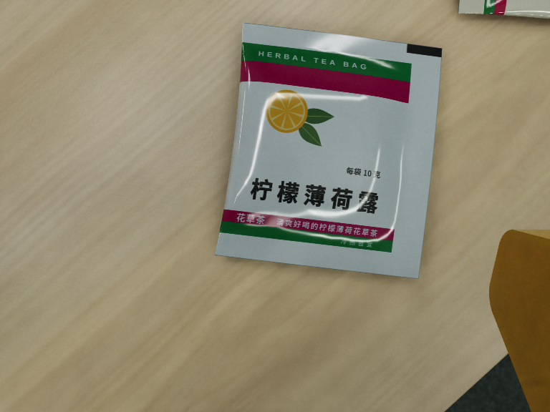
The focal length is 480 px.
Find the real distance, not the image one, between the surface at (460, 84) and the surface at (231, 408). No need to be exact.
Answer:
14 cm
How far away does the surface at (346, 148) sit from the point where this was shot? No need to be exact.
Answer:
16 cm
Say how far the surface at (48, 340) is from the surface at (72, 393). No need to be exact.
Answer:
2 cm
